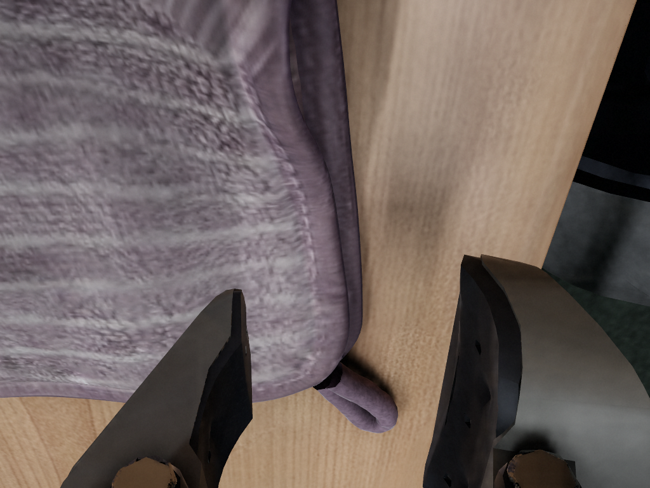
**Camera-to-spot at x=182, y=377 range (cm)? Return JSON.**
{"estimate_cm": 10.3}

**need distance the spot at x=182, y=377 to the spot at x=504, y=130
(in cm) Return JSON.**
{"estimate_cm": 8.4}

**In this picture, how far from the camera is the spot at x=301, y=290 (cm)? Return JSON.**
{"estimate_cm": 15.9}

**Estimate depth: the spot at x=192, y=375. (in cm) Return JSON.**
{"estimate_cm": 10.3}

